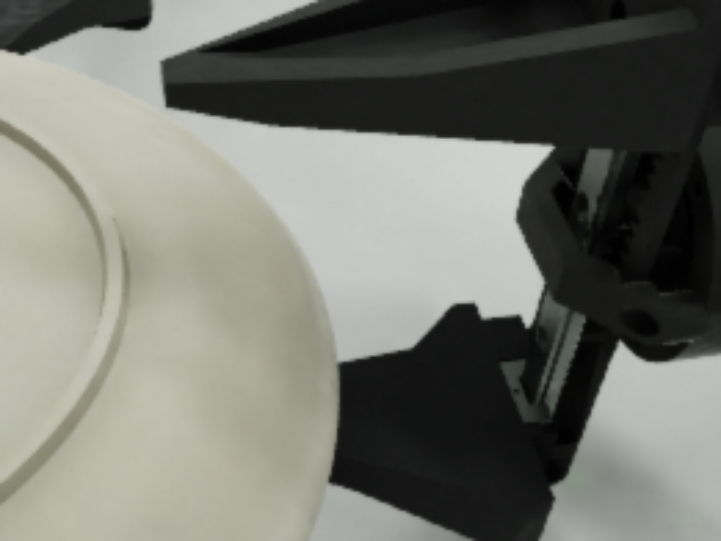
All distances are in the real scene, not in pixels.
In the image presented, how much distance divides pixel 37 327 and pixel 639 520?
7.23 inches

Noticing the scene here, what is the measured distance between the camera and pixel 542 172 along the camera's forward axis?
221mm

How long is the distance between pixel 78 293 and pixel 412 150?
23.6 cm

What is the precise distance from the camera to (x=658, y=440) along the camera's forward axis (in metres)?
0.312

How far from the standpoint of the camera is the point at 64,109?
0.223m

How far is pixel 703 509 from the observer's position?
0.295 m

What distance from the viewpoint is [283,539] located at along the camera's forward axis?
0.554 ft

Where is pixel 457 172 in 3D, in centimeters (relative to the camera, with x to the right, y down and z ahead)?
(3.8, -3.8, 40.0)

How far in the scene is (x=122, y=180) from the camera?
20.8 centimetres

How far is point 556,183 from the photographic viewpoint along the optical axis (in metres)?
0.220

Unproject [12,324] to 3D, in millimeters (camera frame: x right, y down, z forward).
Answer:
(-56, 9, 180)

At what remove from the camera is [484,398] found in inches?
9.58

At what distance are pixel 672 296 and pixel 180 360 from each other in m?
0.093

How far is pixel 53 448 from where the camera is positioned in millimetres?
162

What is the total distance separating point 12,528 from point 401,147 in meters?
0.275

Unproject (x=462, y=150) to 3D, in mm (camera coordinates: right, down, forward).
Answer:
(41, -47, 410)
